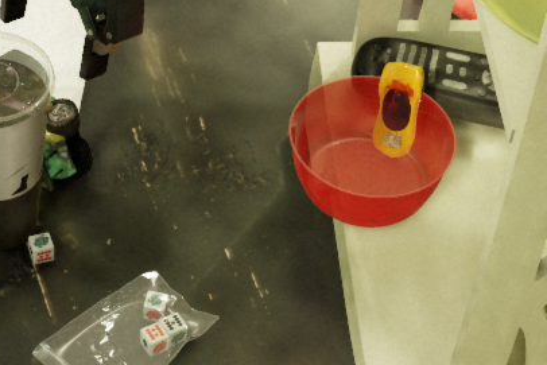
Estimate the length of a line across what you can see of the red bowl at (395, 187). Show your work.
True size ≈ 11.7 cm
Edges: (289, 123), (441, 178)
Apparent size = sqrt((441 - 289)^2 + (178 - 123)^2) = 162 px
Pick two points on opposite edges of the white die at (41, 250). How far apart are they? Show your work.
True size ≈ 2.1 cm
Edges: (38, 234), (44, 262)
Apparent size = sqrt((44 - 38)^2 + (262 - 234)^2) = 29 px
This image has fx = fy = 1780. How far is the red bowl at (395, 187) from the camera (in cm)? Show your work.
Distance = focal length * true size / apparent size = 1780 * 11.7 / 162 = 128.6 cm
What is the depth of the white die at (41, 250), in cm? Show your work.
Distance = focal length * true size / apparent size = 1780 * 2.1 / 29 = 128.9 cm
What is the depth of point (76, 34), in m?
1.505
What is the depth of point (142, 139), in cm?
143.0
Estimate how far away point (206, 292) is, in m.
1.326
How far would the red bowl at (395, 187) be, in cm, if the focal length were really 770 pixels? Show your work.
Distance = focal length * true size / apparent size = 770 * 11.7 / 162 = 55.6 cm
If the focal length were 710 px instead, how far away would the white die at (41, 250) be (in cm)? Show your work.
Distance = focal length * true size / apparent size = 710 * 2.1 / 29 = 51.4 cm
